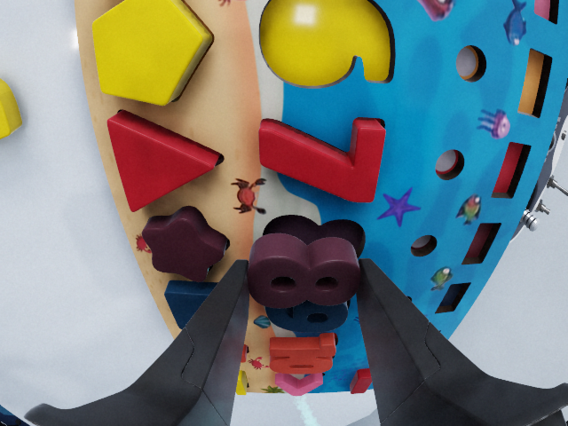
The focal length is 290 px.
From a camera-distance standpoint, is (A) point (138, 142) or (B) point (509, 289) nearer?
(A) point (138, 142)

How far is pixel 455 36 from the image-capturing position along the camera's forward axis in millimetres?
67

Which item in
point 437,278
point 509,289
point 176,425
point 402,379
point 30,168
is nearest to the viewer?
point 176,425

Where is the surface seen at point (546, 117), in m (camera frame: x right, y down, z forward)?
(0.101, -0.037, 0.078)

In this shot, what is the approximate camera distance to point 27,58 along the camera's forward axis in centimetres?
6.7

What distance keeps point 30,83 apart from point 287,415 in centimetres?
46.0

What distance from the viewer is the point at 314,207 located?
0.338 ft

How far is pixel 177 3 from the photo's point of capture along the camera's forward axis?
2.44 inches

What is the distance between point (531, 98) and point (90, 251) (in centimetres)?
20.1

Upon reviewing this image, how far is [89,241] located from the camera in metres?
0.12

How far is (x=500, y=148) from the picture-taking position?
0.09 metres

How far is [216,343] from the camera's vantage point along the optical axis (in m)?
0.06

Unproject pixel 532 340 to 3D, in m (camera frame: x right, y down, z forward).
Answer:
(0.350, 0.179, 0.282)

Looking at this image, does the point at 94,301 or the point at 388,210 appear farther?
the point at 94,301

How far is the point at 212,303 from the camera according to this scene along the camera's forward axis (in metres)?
0.08

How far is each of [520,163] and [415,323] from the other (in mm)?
84

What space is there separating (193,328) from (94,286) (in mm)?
100
